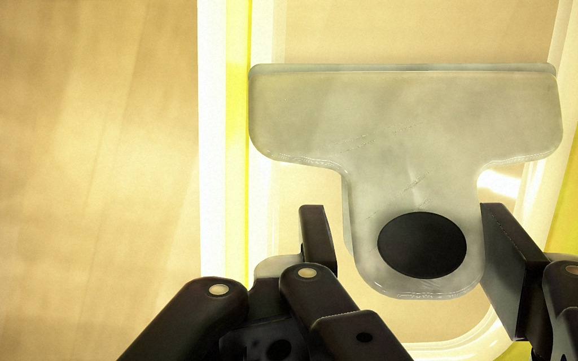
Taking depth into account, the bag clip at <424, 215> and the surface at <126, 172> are 10.1 centimetres apart.
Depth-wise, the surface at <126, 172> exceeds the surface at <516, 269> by 6.1 centimetres.
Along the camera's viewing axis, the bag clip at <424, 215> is 15.7 centimetres out.
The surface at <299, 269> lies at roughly 12.7 centimetres from the camera.
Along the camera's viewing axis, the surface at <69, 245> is 21.1 centimetres out.
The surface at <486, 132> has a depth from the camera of 16.6 centimetres.
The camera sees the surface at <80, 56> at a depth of 18.6 centimetres.
